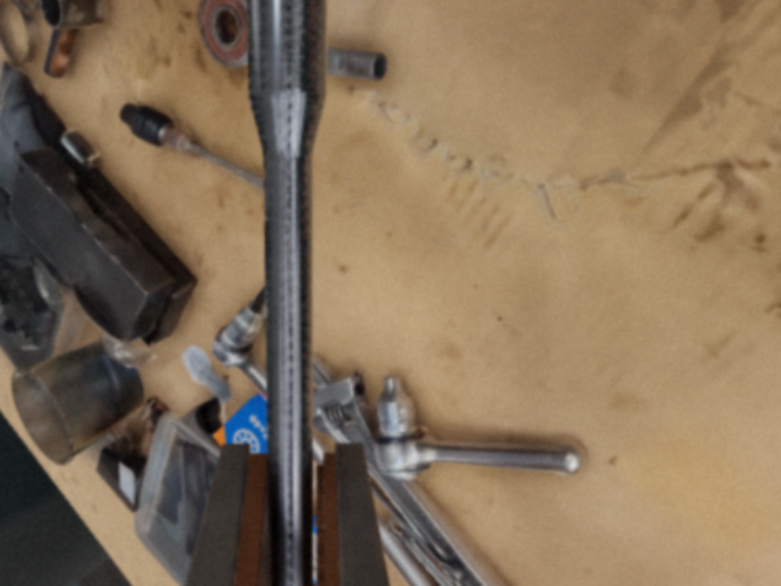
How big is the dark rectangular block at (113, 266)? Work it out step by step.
Actual size ~ 15.3 cm
Edges: (16, 157), (173, 332)
Apparent size = sqrt((173 - 16)**2 + (332 - 157)**2) = 235 px
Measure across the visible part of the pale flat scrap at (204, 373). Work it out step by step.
Actual size ~ 4.7 cm
Edges: (187, 350), (226, 402)
Apparent size = sqrt((226 - 187)**2 + (402 - 350)**2) = 65 px
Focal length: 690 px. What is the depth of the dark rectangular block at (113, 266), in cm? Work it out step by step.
Depth = focal length * actual size / apparent size = 690 * 15.3 / 235 = 44.9 cm
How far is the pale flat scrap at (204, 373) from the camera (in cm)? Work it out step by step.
Depth = focal length * actual size / apparent size = 690 * 4.7 / 65 = 49.9 cm
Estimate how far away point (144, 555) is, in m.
0.684
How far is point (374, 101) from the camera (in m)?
0.316
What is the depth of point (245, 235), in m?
0.411
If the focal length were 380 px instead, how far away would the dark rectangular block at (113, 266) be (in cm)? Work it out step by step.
Depth = focal length * actual size / apparent size = 380 * 15.3 / 235 = 24.7 cm
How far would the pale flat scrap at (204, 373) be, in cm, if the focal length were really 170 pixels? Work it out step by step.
Depth = focal length * actual size / apparent size = 170 * 4.7 / 65 = 12.3 cm
